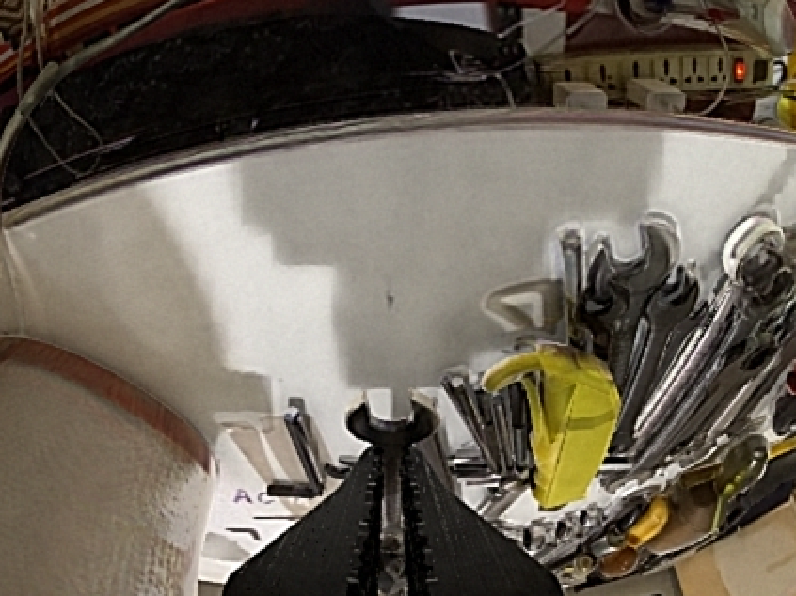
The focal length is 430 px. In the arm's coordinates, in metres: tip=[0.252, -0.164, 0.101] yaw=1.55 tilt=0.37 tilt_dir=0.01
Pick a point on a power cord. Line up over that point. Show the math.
Power cord: at (49, 78)
Going straight down, the gripper lands at: (390, 370)
Error right in the picture ≈ -0.126 m
Error up in the picture ≈ 0.113 m
Picture right, in the arm's axes = (cos(yaw), sin(yaw)) = (cos(1.55), sin(1.55)) = (0.021, 1.000)
Picture up, in the arm's axes = (-sin(yaw), cos(yaw)) = (-1.000, 0.021)
Move = error right × picture right + error up × picture up = -0.126 × (0.021, 1.000) + 0.113 × (-1.000, 0.021) = (-0.116, -0.124) m
New position = tip + move = (0.252, -0.164) + (-0.116, -0.124) = (0.136, -0.288) m
Distance to move = √((-0.116)² + (-0.124)²) = 0.170 m
Already lined up (within 0.02 m)? 0.170 ≥ 0.02, so no
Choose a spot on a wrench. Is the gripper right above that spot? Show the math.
Wrench: at (672, 386)
Going straight down, the gripper lands at: (390, 370)
Error right in the picture ≈ 0.126 m
Error up in the picture ≈ -0.012 m
Picture right, in the arm's axes = (cos(yaw), sin(yaw)) = (cos(1.55), sin(1.55)) = (0.021, 1.000)
Picture up, in the arm's axes = (-sin(yaw), cos(yaw)) = (-1.000, 0.021)
Move = error right × picture right + error up × picture up = 0.126 × (0.021, 1.000) + (-0.012) × (-1.000, 0.021) = (0.015, 0.126) m
New position = tip + move = (0.252, -0.164) + (0.015, 0.126) = (0.267, -0.038) m
Distance to move = √(0.015² + 0.126²) = 0.127 m
Lined up (within 0.02 m)? 0.127 ≥ 0.02, so no
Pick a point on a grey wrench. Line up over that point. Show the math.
Grey wrench: at (736, 354)
Going straight down, the gripper lands at: (390, 370)
Error right in the picture ≈ 0.140 m
Error up in the picture ≈ 0.019 m
Picture right, in the arm's axes = (cos(yaw), sin(yaw)) = (cos(1.55), sin(1.55)) = (0.021, 1.000)
Picture up, in the arm's axes = (-sin(yaw), cos(yaw)) = (-1.000, 0.021)
Move = error right × picture right + error up × picture up = 0.140 × (0.021, 1.000) + 0.019 × (-1.000, 0.021) = (-0.016, 0.140) m
New position = tip + move = (0.252, -0.164) + (-0.016, 0.140) = (0.236, -0.024) m
Distance to move = √((-0.016)² + 0.140²) = 0.141 m
Already lined up (within 0.02 m)? 0.141 ≥ 0.02, so no
